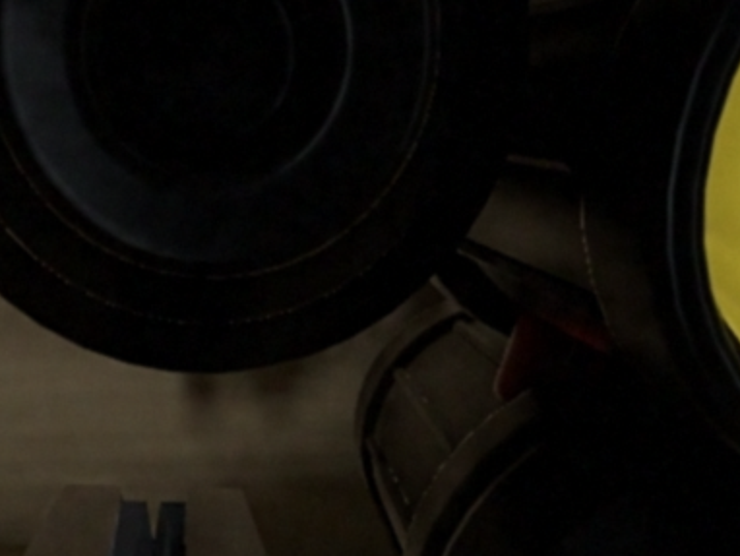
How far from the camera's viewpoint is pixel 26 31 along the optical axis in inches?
1.38

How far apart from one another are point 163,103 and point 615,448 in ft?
0.128

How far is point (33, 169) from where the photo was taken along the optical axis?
36 mm

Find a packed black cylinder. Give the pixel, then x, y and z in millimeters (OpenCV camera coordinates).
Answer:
(345, 115), at (-1, -7, 38)

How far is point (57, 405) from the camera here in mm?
105

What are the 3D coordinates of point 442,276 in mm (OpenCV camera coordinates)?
(6, 0, 81)

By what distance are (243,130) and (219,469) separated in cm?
7.8

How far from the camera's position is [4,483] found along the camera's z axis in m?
0.105

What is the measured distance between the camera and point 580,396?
0.068m

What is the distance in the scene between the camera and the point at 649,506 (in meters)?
0.059

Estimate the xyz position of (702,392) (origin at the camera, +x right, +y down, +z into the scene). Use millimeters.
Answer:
(15, 6, 44)

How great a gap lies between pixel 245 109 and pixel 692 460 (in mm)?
38

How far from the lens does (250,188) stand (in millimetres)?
38

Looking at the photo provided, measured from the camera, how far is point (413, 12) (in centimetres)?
3.8

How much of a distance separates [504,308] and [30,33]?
0.054 m
